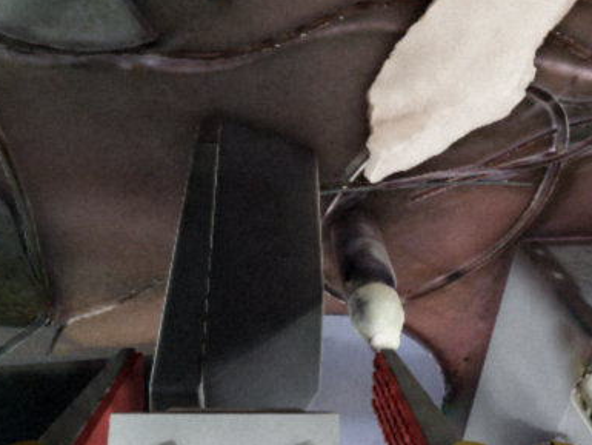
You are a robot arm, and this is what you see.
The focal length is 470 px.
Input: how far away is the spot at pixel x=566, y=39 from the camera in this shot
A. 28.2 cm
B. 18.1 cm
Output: A. 28.2 cm
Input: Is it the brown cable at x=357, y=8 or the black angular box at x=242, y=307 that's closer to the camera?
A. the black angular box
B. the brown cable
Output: A. the black angular box
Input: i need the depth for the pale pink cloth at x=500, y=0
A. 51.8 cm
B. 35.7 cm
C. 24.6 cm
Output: C. 24.6 cm
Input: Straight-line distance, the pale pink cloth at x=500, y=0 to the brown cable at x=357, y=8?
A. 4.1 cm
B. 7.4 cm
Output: B. 7.4 cm
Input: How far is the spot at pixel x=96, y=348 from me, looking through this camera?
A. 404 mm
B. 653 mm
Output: A. 404 mm
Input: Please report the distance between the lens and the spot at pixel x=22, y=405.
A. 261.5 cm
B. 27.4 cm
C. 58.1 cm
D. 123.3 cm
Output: B. 27.4 cm
